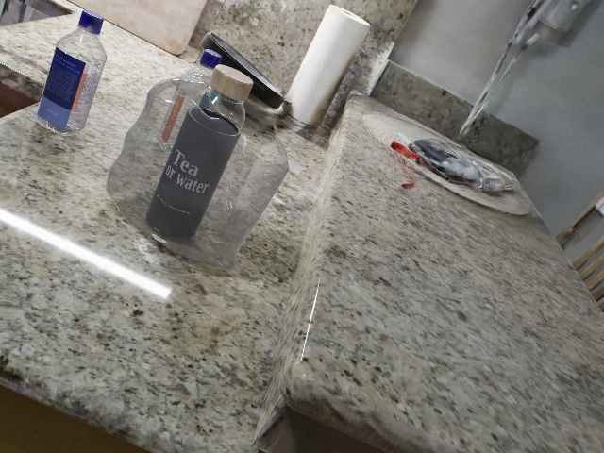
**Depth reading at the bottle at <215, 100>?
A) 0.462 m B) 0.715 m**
B

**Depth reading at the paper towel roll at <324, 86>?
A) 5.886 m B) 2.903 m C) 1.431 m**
C

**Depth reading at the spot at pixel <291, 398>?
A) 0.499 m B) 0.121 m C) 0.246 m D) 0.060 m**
A

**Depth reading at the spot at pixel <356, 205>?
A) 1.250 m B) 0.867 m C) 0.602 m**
B

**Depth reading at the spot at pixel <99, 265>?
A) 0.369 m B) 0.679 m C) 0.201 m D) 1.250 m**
B

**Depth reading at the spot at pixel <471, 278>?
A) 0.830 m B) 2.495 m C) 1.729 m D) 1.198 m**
A

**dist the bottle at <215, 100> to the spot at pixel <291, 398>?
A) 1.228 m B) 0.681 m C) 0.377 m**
C

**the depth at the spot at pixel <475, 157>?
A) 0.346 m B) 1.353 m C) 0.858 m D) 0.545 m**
B

